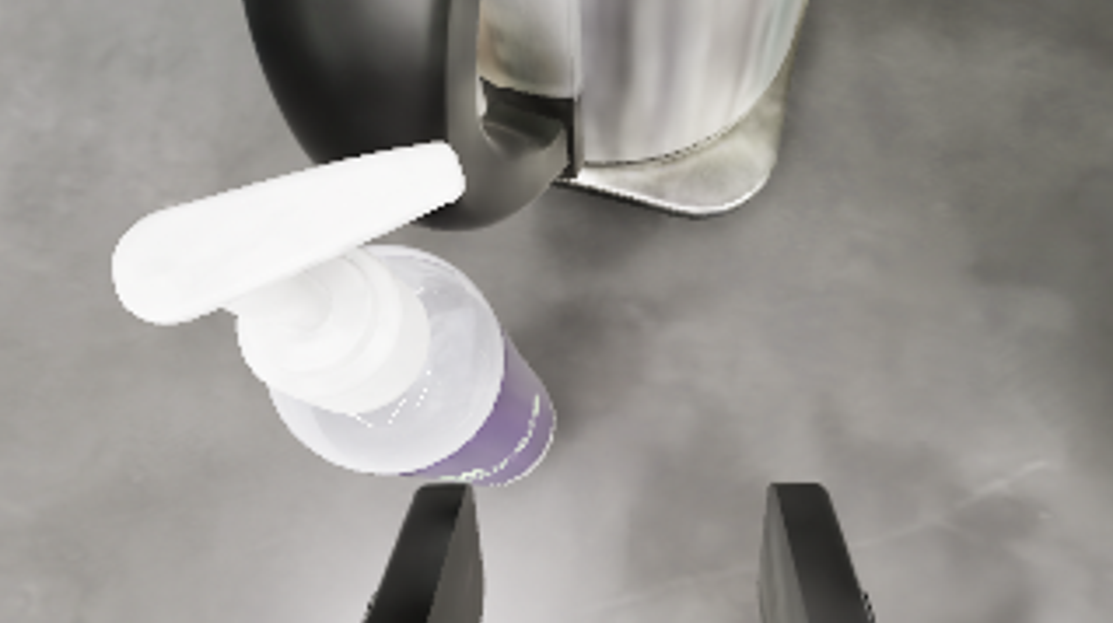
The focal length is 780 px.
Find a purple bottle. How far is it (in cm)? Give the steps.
Pixel: (477, 414)
Edge pixels: (373, 472), (486, 299)
Apparent size = √((486 - 373)² + (472 - 299)²) = 207 px
Actual size ≈ 4.1 cm
Depth = focal length · actual size / apparent size = 780 · 4.1 / 207 = 15.4 cm
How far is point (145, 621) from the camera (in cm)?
28.0
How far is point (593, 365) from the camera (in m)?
0.303
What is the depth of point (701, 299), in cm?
30.9
